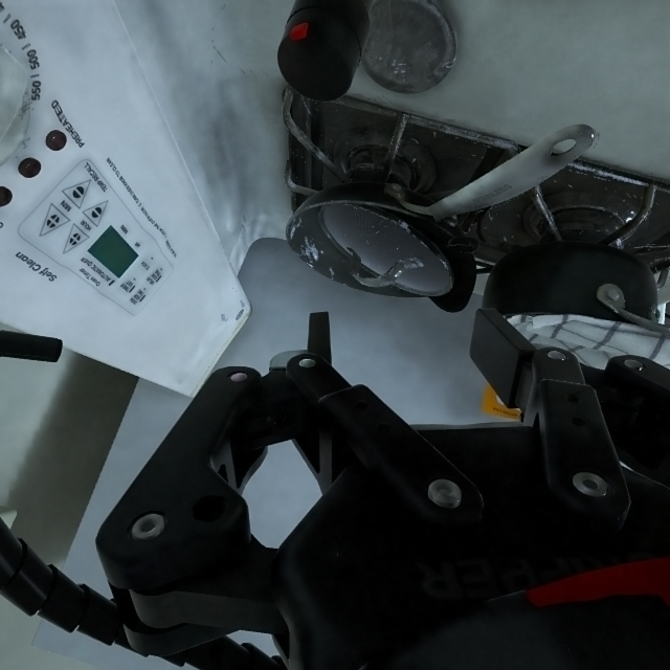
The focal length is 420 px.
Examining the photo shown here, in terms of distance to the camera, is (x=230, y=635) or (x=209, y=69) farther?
(x=230, y=635)

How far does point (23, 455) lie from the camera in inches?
23.26

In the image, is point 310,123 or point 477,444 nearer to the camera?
point 477,444

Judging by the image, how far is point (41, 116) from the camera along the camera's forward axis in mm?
186

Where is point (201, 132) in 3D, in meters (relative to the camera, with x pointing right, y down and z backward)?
(-0.125, -0.190, -0.395)

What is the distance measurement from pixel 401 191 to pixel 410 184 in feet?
0.386

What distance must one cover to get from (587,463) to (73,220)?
0.263 meters

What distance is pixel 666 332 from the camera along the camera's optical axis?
0.342m

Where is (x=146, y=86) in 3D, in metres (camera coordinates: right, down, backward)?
(-0.103, -0.135, -0.229)

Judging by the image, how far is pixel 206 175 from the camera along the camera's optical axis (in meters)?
0.435

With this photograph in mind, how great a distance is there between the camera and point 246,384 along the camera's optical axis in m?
0.107

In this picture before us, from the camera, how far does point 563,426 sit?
8.6 centimetres

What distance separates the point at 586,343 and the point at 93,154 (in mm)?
430

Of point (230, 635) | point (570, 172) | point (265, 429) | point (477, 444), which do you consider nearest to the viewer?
point (477, 444)

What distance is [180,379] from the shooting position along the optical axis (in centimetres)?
50.2

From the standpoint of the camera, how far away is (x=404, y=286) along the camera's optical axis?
0.534 meters

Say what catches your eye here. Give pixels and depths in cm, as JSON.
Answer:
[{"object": "black pan", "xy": [541, 287], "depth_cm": 39.7}, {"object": "pot lid", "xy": [364, 233], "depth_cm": 43.7}, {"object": "frying pan", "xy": [504, 182], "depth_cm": 25.8}, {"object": "grate", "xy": [640, 217], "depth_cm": 36.4}]

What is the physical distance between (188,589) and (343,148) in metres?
0.463
